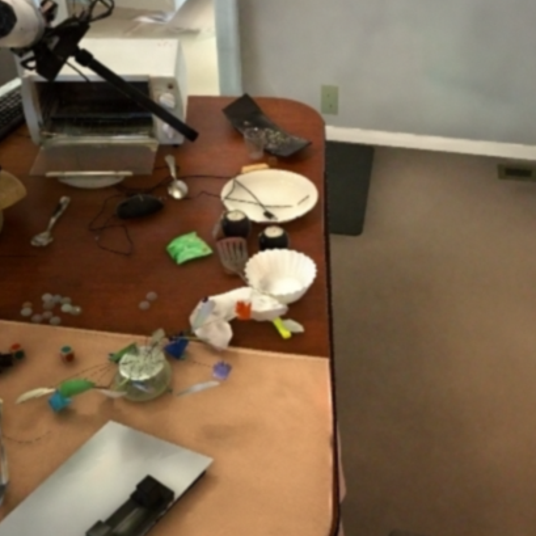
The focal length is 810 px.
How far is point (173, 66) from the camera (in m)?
1.974
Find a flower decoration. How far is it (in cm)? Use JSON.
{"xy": [143, 366], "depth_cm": 136.2}
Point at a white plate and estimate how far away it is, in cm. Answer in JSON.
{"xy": [279, 189], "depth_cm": 193.4}
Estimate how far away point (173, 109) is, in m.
1.984
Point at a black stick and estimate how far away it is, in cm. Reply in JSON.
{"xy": [85, 62], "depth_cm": 174.2}
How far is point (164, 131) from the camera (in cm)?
201.6
